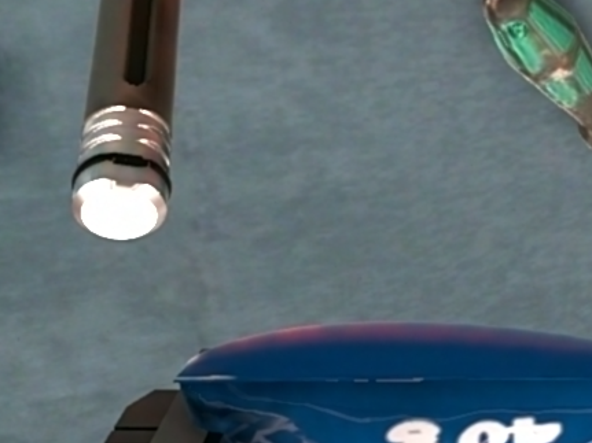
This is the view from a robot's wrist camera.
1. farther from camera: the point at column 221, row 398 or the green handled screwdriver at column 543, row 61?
The green handled screwdriver at column 543, row 61.
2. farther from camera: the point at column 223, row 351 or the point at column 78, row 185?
The point at column 78, row 185.
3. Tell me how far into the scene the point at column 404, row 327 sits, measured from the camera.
~134 mm.
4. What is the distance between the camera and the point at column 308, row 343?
~129 mm.
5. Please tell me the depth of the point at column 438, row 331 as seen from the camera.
~133 mm.
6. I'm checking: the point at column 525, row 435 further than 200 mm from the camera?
No.
